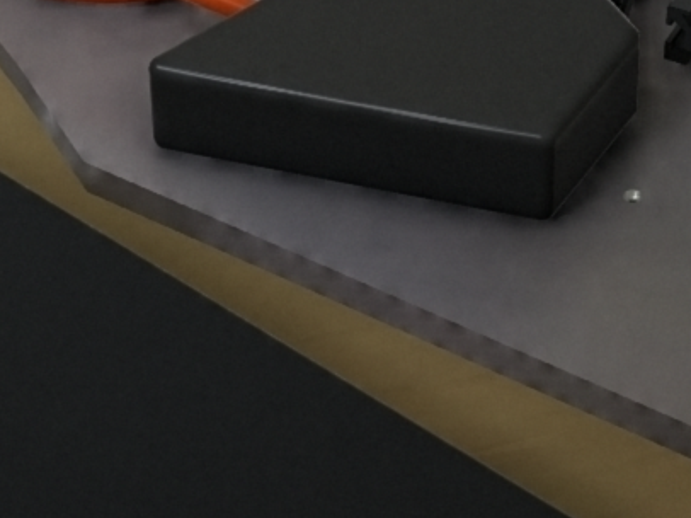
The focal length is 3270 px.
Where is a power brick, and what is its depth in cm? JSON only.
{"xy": [268, 87], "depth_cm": 90.1}
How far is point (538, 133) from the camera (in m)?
0.876
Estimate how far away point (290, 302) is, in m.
0.891
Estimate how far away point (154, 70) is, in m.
0.913
